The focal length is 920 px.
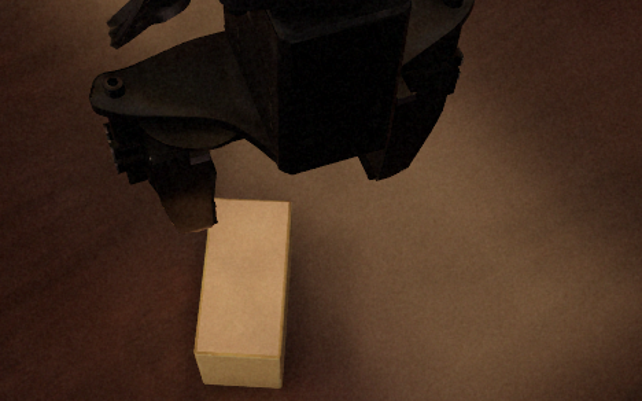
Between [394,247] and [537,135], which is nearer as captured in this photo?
[394,247]

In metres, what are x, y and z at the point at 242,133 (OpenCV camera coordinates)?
(-0.019, -0.016, 0.219)

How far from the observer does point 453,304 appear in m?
0.34

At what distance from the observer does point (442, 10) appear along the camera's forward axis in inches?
9.45

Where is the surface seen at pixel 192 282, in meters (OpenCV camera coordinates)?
(-0.048, 0.030, 0.340)

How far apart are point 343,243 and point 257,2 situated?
18.7cm

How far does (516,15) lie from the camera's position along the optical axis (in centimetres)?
41.5

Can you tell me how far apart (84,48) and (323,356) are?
0.18 m

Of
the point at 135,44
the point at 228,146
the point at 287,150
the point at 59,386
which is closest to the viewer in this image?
the point at 287,150

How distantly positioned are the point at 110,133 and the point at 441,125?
0.584 feet

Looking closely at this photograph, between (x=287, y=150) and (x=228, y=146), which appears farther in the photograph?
(x=228, y=146)

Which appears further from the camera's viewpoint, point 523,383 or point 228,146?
point 228,146

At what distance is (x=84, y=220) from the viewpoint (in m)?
0.35

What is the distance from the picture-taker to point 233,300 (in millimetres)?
306

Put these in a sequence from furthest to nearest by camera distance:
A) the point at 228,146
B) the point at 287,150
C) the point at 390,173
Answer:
the point at 228,146, the point at 390,173, the point at 287,150

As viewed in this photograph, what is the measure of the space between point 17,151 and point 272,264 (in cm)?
12.7

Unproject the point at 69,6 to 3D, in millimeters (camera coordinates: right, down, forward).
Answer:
(-113, -87, 412)

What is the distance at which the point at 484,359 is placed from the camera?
32.7 centimetres

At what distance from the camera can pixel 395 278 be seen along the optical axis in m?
0.34

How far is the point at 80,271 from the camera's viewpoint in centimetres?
34.1

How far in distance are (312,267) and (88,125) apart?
0.11 metres

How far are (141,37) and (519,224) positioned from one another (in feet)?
0.59

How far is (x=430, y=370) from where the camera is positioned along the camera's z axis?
1.064 feet
